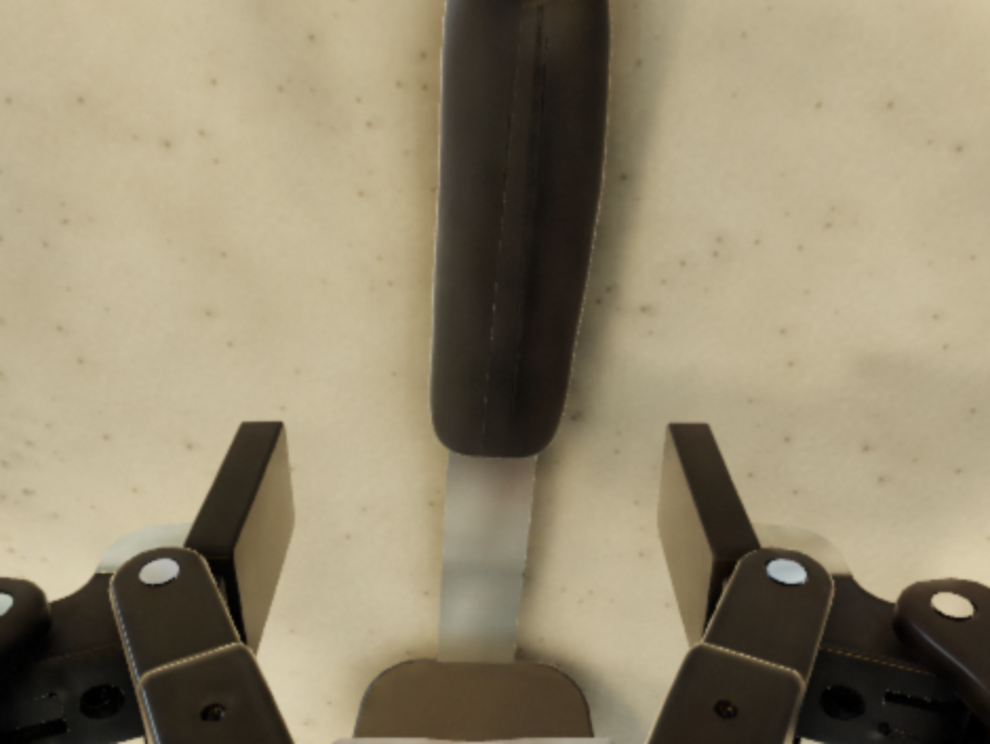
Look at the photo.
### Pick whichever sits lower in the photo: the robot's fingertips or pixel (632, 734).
Pixel (632, 734).

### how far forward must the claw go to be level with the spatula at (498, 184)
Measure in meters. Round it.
Roughly 0.04 meters.

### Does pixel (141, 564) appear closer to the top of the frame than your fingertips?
No.

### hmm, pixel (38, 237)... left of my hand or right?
Left.

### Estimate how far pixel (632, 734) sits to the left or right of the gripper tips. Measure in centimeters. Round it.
4 centimeters to the right.

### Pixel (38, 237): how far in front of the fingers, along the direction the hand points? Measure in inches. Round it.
Roughly 2 inches.

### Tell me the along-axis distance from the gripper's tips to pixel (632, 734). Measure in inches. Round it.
Roughly 2 inches.

